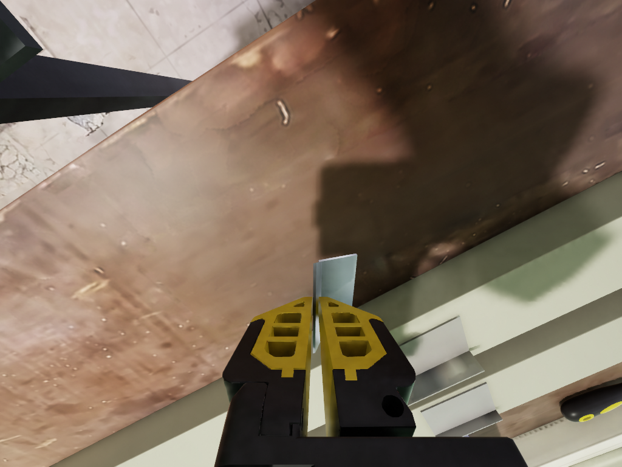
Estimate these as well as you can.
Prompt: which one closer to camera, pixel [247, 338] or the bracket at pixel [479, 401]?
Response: It's pixel [247, 338].

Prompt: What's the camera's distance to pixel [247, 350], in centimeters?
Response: It's about 9.4 cm away.

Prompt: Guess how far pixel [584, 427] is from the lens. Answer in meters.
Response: Around 0.372 m.

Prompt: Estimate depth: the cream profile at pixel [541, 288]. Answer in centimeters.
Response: It's roughly 20.6 cm from the lens.

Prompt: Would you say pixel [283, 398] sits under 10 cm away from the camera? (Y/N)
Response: Y

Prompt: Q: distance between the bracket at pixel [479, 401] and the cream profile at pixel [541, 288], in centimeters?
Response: I get 13.8 cm.

